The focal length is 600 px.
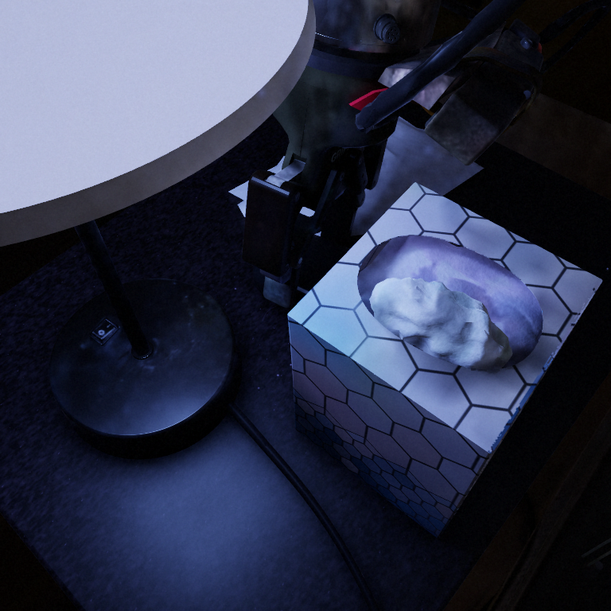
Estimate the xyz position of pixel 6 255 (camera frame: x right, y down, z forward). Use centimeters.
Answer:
(-66.0, -11.0, 133.2)

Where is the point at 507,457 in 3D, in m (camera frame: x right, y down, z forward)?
(0.126, 0.094, 0.375)

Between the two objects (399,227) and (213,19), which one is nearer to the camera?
(213,19)

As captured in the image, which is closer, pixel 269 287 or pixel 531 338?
pixel 531 338

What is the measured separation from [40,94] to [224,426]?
28.1 centimetres

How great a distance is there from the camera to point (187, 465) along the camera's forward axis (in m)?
0.375

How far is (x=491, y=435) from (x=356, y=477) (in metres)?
0.140

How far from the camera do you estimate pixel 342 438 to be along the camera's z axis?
34.1 cm

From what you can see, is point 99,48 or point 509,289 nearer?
point 99,48

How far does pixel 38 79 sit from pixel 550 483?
3.523ft

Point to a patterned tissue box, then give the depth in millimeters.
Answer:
[386,362], 266 millimeters

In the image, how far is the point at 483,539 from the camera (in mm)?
348

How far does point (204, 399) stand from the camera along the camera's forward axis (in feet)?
1.196

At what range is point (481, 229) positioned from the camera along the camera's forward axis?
31.1 cm

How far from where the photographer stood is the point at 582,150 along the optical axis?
1.313 meters

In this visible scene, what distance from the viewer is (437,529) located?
33.7 centimetres

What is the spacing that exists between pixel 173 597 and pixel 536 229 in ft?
1.217

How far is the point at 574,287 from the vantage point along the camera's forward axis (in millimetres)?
289
